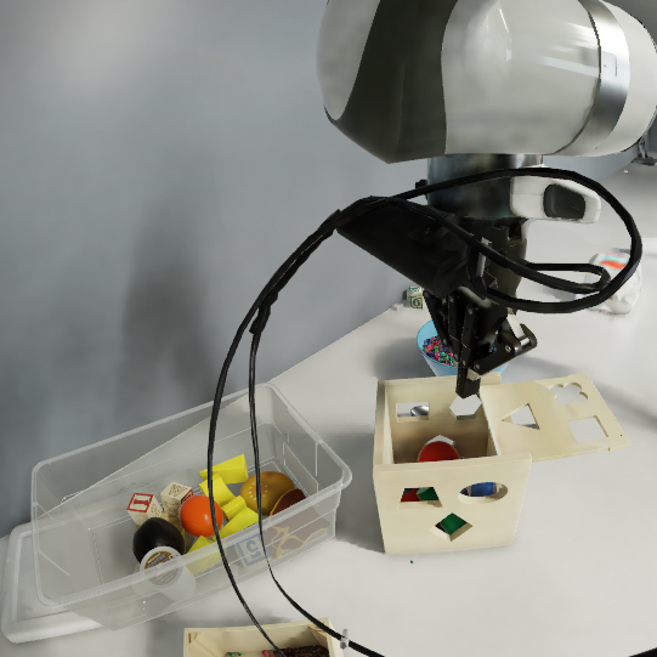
what depth is the spot at column 227, row 244 at
61.8 centimetres.

How far into the scene is the spot at column 562, row 108, counting from the camera?
13.2 centimetres.

Estimate the distance between the camera and the wooden shape sorter cube at column 493, row 424.
37.1 centimetres.

